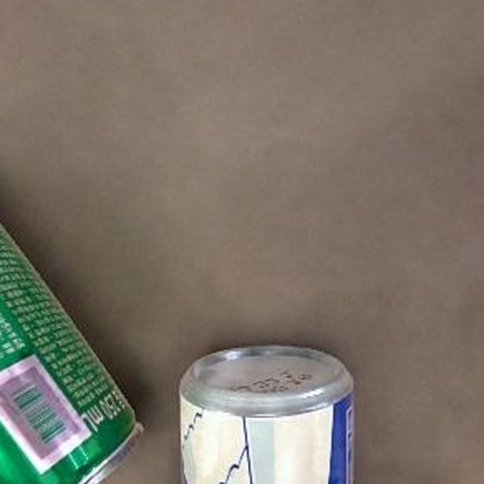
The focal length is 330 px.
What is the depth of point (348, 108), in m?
0.125
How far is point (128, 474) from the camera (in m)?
0.133
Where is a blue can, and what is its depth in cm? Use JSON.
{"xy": [269, 431], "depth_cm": 7.7}
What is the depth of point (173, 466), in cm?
13.3
